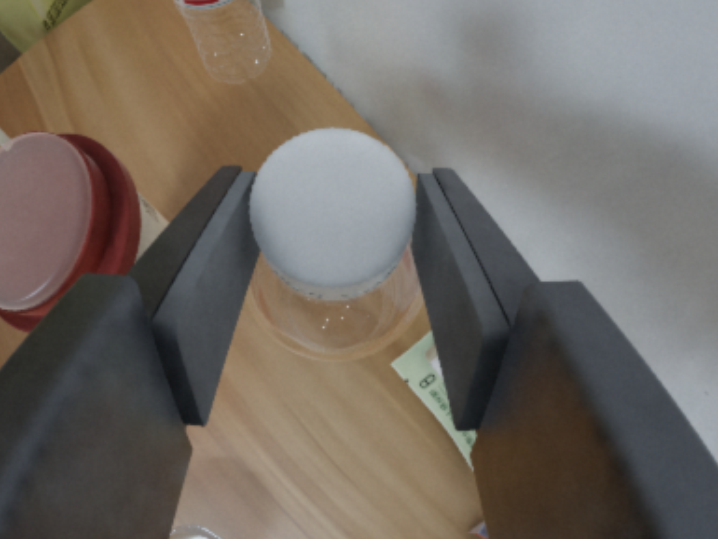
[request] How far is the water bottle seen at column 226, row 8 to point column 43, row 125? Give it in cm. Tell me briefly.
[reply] approx 23.3cm
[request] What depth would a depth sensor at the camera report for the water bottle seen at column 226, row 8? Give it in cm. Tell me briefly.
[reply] About 24.6cm.
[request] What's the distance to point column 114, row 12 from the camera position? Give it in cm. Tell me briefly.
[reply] Looks like 34.9cm.
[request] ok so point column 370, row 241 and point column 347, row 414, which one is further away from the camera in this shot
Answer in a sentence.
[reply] My answer is point column 347, row 414.
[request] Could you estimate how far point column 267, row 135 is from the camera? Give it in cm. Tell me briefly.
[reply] 33.4cm, roughly.
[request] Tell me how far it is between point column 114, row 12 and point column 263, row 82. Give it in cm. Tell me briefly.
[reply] Close to 20.5cm.
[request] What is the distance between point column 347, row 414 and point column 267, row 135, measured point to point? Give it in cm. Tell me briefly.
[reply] Close to 22.4cm.
